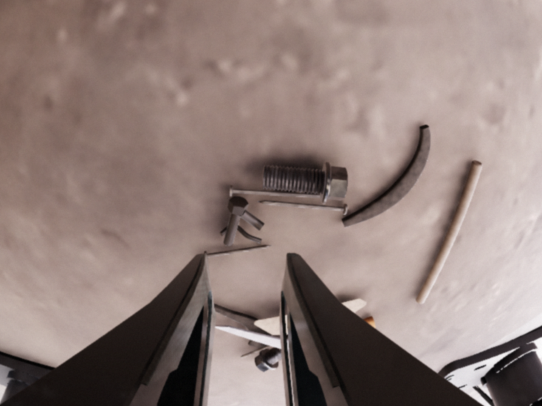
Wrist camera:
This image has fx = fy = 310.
The thin wooden stick @ (432, 278) or the dark curved strip @ (420, 162): which one is nearer the camera?
Answer: The dark curved strip.
Depth reading at the bolt @ (297, 181)? (Unit: mm)
Answer: 100mm.
Which is closest to the camera between the surface at (252, 232) and the surface at (42, 358)?
Answer: The surface at (252, 232).
Given the surface at (192, 195) and the surface at (240, 288), return the one farther from the camera.
Answer: The surface at (240, 288).
